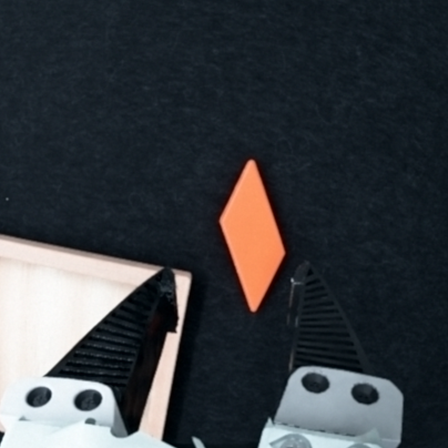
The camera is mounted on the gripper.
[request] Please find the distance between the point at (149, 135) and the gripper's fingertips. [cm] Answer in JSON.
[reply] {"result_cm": 9.3}
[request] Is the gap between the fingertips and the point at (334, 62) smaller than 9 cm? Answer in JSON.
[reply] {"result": false}
